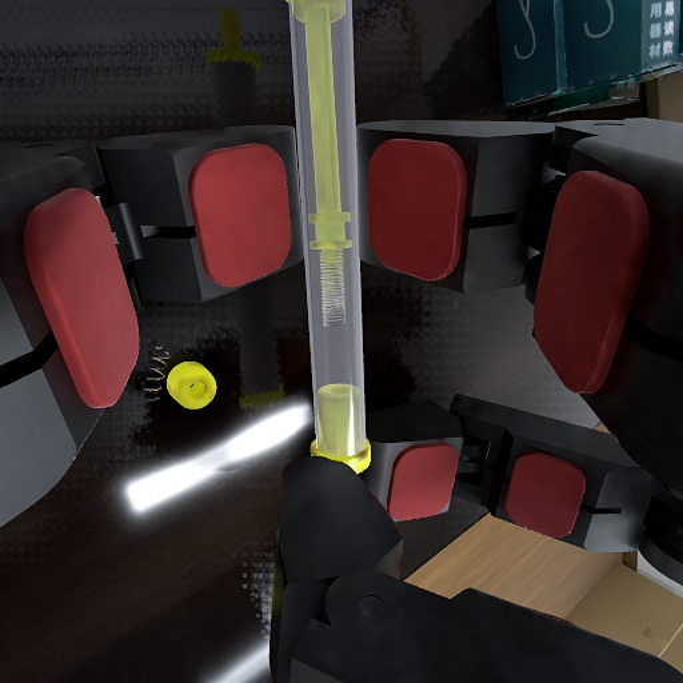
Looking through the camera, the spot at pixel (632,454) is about 0.068 meters away.
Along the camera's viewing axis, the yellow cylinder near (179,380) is 0.157 meters out.
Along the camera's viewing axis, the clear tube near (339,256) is 0.143 meters out.
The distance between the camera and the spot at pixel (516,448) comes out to 0.190 meters.
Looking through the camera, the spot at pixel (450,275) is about 0.119 meters away.
